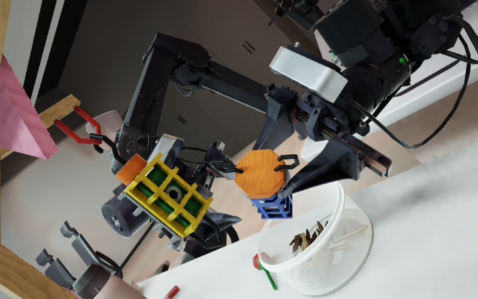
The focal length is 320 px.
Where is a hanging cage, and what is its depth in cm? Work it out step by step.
Pixel: (137, 197)
Edge pixels: (89, 133), (219, 246)
Size in pixels = √((219 − 89)² + (246 − 133)²) = 172 px
Actual size ≈ 14.9 cm
Distance = focal length × actual size / size in pixels = 320 × 14.9 / 172 = 27.7 cm
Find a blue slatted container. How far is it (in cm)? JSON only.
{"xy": [277, 200], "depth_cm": 33.3}
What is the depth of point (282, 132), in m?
0.38
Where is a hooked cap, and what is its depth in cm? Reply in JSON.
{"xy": [266, 166], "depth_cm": 32.7}
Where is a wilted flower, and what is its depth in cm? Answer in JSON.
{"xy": [300, 237], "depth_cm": 49.1}
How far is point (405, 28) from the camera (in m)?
0.36
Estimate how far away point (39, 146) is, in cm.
9.7
